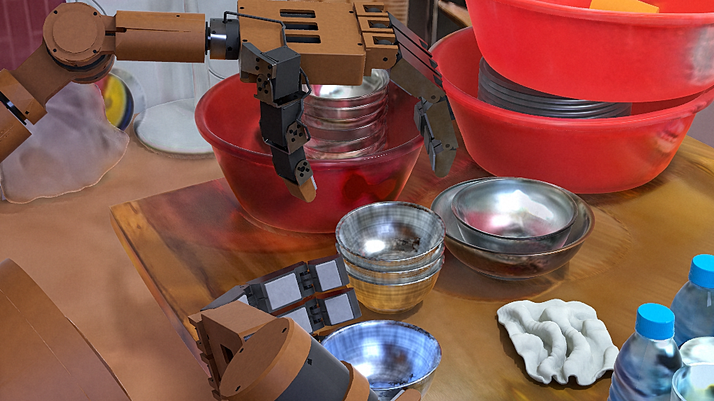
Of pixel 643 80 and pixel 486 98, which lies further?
pixel 486 98

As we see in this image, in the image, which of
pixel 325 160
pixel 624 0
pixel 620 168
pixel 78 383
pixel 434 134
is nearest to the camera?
pixel 78 383

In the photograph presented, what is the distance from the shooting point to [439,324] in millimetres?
1171

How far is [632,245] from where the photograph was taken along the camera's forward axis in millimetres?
1314

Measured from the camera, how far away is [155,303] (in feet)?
8.30

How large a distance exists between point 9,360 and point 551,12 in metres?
1.02

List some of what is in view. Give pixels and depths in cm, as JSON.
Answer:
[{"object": "white cloth", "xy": [534, 330], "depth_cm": 113.2}, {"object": "steel bowl", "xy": [388, 299], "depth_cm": 115.3}]

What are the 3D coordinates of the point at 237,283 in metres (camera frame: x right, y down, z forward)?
(-0.137, 0.095, 1.243)

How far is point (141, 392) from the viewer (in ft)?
7.35

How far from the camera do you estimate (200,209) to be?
1.40 metres

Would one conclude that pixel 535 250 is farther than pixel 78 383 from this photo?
Yes

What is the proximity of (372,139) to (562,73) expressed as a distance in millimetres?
252

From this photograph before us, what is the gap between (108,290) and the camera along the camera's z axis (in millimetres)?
2580

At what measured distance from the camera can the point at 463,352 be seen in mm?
1126

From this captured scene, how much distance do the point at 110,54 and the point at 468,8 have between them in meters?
0.51

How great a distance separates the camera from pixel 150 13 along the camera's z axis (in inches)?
42.79

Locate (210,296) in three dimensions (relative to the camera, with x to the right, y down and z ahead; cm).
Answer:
(-16.4, 10.8, 122.0)

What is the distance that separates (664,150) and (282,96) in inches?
22.99
